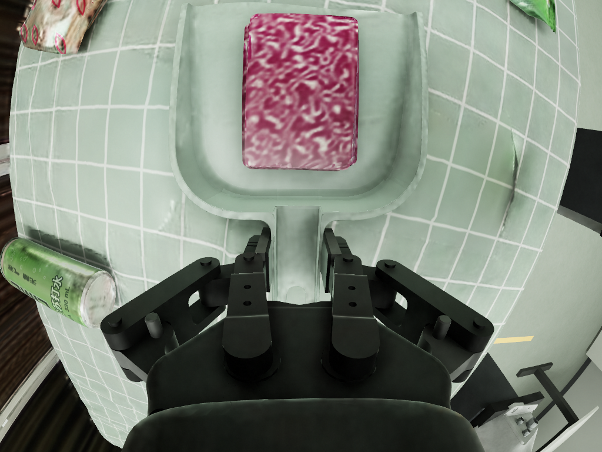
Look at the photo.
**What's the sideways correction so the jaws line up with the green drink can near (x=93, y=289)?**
About 174 millimeters left.

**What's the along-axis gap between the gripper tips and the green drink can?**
Something like 5 millimeters.

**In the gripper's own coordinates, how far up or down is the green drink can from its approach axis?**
A correction of 45 millimeters down.

